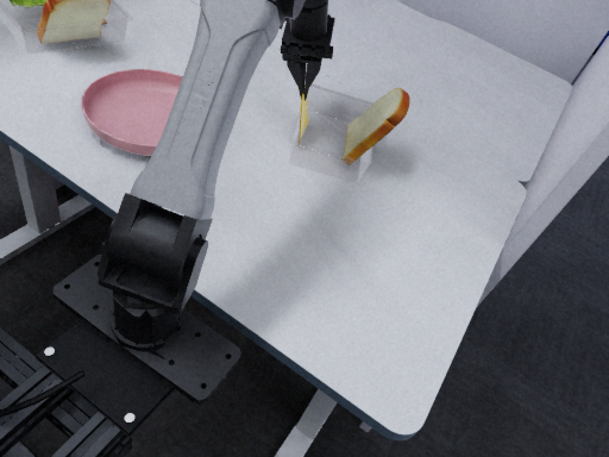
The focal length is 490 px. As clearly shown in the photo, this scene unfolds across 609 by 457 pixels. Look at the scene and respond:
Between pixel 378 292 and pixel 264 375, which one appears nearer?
pixel 378 292

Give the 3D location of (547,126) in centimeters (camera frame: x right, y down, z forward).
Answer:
(56.3, -23.5, 113.3)

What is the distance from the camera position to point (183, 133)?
416mm

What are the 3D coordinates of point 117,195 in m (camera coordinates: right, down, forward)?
(-0.258, -0.045, 0.674)

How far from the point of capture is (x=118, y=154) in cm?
73.0

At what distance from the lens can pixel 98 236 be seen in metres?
1.536

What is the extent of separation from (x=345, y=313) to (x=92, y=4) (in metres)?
0.656

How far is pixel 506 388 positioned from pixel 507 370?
0.220 ft

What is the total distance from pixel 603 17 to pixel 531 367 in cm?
104.8

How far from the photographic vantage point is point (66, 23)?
83.7 centimetres

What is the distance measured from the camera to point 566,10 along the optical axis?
4.179ft

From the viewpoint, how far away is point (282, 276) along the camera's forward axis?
2.125 feet

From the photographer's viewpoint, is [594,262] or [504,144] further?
[594,262]

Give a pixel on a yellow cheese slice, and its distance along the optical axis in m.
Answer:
[306, 120], 0.882 m

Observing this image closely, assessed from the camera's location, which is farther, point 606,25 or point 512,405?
point 512,405

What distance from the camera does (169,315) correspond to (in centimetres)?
46.6

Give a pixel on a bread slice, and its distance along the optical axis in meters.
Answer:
(362,133), 0.820 meters

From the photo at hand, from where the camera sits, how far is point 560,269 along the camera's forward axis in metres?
1.966

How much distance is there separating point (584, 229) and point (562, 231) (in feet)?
0.461
